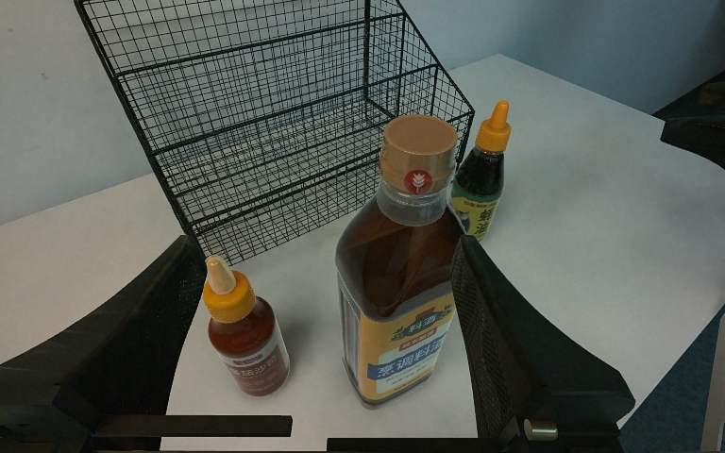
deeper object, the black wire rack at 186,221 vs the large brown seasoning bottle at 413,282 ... the black wire rack
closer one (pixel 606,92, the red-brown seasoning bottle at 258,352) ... the red-brown seasoning bottle at 258,352
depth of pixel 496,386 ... 10 cm
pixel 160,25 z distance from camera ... 45 cm
